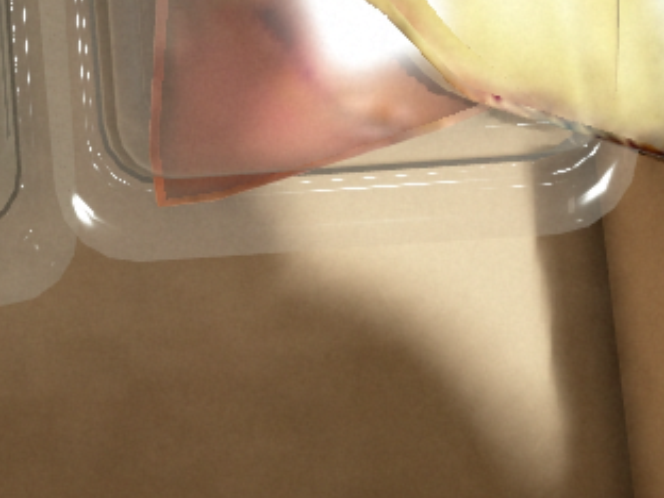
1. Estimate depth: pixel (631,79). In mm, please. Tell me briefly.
174 mm.
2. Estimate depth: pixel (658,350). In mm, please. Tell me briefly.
216 mm.
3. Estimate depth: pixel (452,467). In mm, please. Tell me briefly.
239 mm.
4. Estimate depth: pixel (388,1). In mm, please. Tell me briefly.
163 mm.
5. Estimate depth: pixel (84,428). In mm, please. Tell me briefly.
228 mm.
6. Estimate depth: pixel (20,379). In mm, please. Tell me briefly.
224 mm.
